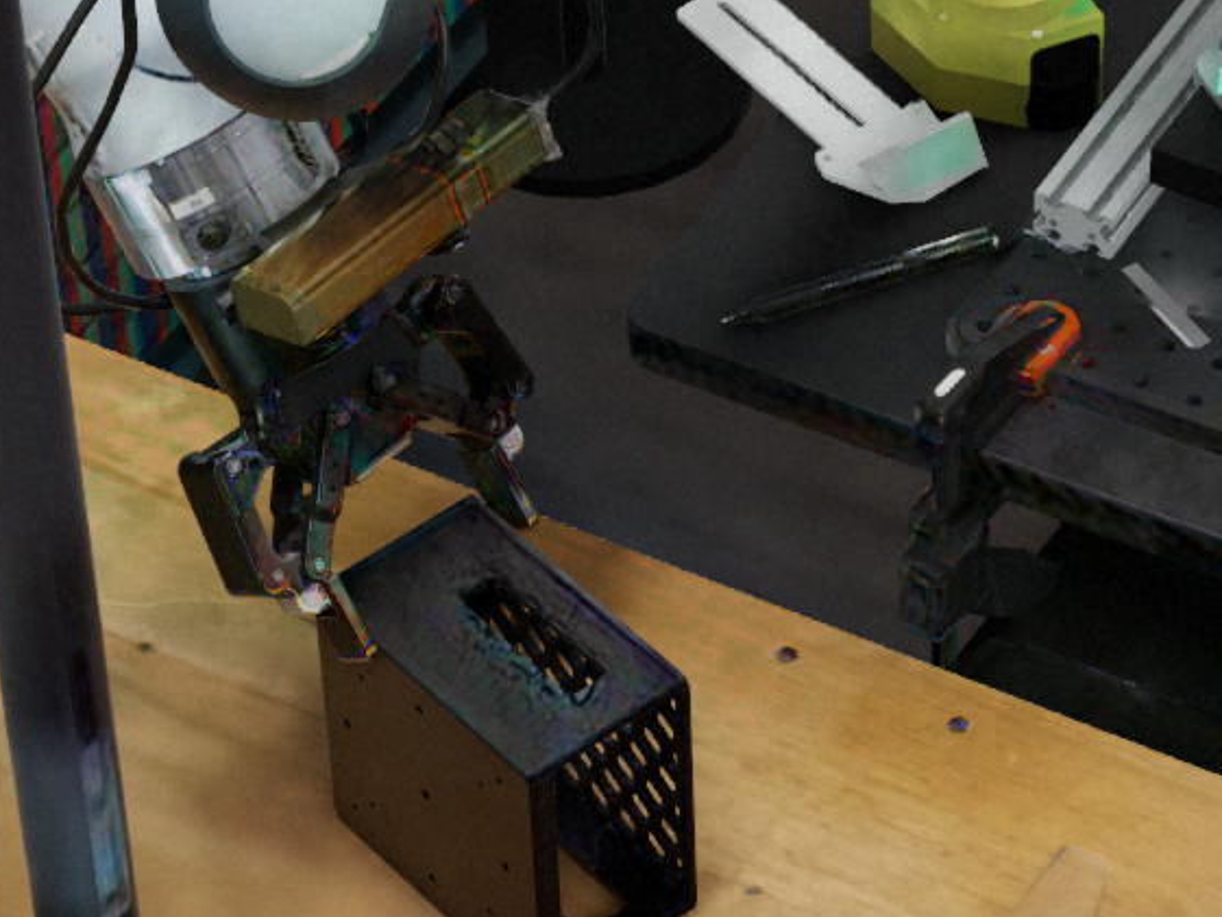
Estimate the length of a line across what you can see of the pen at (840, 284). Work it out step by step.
Physical size: about 13.2 cm
Edge pixels: (721, 322), (1001, 234)
Size in the image = sqrt((1001 - 721)^2 + (322 - 234)^2) = 294 px
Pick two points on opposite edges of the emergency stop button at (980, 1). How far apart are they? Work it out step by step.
Physical size: about 10.2 cm
Edge pixels: (871, 1), (1090, 1)
Size in the image = 1090 - 871 = 219 px
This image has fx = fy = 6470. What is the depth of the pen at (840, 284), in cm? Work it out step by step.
Distance from the camera = focal length * physical size / size in the image = 6470 * 13.2 / 294 = 290.5 cm
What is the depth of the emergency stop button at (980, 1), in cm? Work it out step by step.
Distance from the camera = focal length * physical size / size in the image = 6470 * 10.2 / 219 = 301.3 cm
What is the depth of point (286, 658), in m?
2.664
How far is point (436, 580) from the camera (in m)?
2.502
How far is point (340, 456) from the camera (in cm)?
246.5
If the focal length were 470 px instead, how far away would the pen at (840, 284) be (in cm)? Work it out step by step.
Distance from the camera = focal length * physical size / size in the image = 470 * 13.2 / 294 = 21.1 cm
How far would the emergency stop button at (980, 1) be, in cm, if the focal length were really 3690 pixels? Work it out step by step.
Distance from the camera = focal length * physical size / size in the image = 3690 * 10.2 / 219 = 171.9 cm
